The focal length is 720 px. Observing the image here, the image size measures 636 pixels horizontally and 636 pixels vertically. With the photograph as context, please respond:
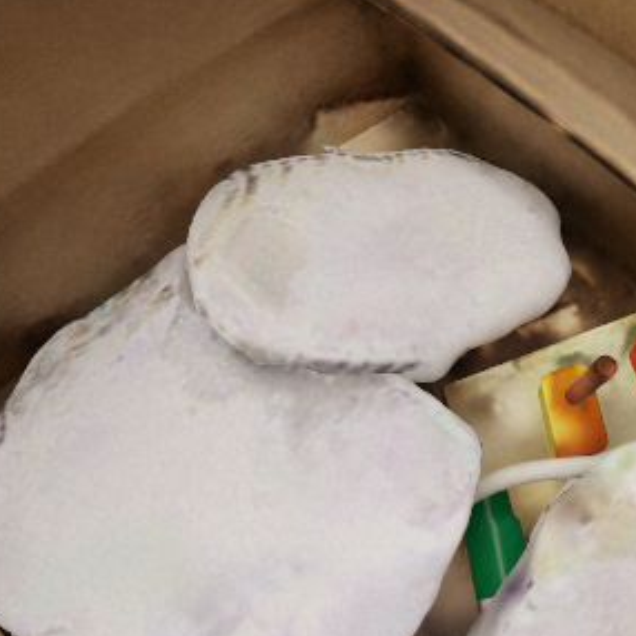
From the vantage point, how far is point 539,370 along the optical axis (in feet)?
0.830

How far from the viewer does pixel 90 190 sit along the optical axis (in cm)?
26.5

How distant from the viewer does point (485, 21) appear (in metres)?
0.236

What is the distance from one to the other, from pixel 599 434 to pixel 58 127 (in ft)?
0.702

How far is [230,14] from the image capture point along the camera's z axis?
24.8 centimetres

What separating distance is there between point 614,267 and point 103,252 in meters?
0.213

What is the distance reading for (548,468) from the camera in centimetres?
19.6

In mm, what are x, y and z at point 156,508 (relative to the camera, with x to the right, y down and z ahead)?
(-50, 56, 210)

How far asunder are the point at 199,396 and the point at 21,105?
11.5 centimetres

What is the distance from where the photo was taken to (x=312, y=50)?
0.285 metres

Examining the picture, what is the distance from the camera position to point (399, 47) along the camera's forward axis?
313mm

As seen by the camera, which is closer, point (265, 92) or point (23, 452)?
point (23, 452)

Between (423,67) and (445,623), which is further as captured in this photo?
(423,67)

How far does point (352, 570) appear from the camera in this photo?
0.605ft

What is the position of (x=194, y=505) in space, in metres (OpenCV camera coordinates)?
(-0.038, 0.055, 0.208)

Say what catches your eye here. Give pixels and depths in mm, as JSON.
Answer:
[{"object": "white cloth", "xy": [192, 563], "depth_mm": 197}]

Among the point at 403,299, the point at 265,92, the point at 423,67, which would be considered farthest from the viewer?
the point at 423,67

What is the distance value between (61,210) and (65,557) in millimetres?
128
